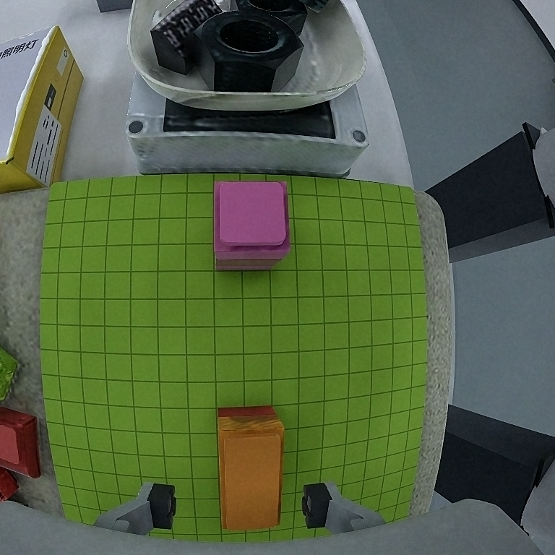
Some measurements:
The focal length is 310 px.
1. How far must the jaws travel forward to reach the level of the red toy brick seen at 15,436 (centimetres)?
I'd say 1.7 centimetres.
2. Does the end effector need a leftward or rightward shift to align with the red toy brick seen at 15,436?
From what I can see, left.
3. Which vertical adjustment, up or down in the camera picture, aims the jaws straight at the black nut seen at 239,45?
Up, in its own frame.
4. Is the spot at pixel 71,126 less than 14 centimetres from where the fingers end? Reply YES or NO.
NO
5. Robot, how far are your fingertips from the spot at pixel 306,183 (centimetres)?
It's 18.3 centimetres.
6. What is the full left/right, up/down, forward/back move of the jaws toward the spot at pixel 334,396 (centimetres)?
Head 5.9 centimetres right, 3.5 centimetres up and 4.8 centimetres forward.
